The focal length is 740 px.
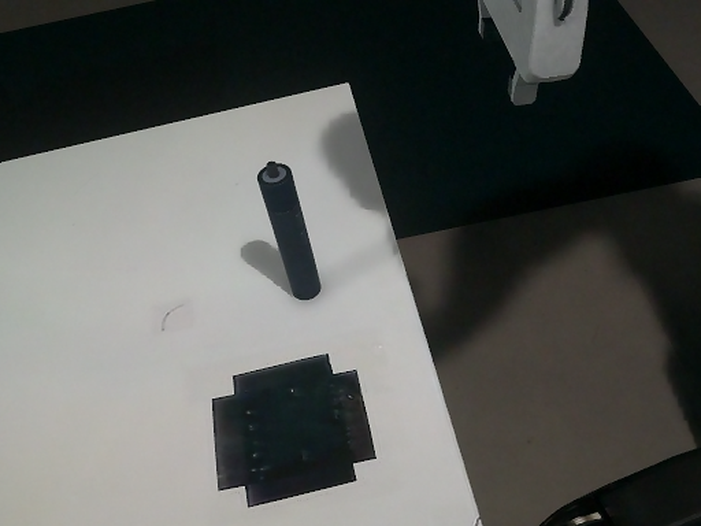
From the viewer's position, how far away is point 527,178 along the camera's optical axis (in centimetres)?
198.0

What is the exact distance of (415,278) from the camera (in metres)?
1.814

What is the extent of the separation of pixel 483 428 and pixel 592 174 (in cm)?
80.7

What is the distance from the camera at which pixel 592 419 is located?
149.7 cm

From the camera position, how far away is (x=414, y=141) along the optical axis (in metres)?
2.153

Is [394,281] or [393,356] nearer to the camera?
[393,356]

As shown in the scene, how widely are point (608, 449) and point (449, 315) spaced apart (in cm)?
45.9

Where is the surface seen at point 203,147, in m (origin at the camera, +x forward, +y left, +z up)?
(1.042, 0.208, 0.163)

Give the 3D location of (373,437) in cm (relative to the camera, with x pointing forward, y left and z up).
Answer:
(70.0, -2.1, -16.6)

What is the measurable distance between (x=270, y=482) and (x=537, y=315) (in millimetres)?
1124

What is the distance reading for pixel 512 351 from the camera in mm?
1633

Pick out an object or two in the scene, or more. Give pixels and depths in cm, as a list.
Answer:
- black cylinder [282, 192]: 70.5 cm

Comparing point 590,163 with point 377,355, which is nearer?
point 377,355

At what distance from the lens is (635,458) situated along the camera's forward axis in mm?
1430

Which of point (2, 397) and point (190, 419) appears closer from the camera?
point (190, 419)

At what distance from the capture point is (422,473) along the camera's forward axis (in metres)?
0.669

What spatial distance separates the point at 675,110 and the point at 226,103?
1.372 m

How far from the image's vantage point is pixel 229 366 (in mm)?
781
